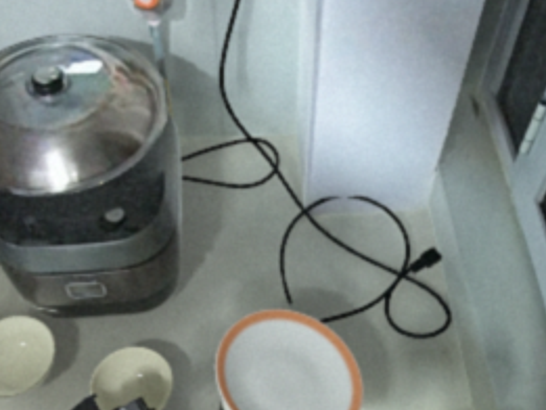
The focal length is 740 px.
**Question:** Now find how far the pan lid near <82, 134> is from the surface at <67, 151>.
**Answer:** 0.030 m

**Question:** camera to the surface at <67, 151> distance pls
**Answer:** 0.935 m

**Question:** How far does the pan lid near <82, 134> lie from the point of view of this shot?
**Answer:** 0.948 m

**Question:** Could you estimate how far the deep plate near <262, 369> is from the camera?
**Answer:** 0.945 m

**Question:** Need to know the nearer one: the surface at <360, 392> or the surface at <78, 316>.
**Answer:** the surface at <360, 392>

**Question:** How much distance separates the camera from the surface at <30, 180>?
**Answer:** 0.928 m

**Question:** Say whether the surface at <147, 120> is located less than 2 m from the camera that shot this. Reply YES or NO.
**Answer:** YES

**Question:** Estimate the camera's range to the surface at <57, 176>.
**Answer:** 0.929 m

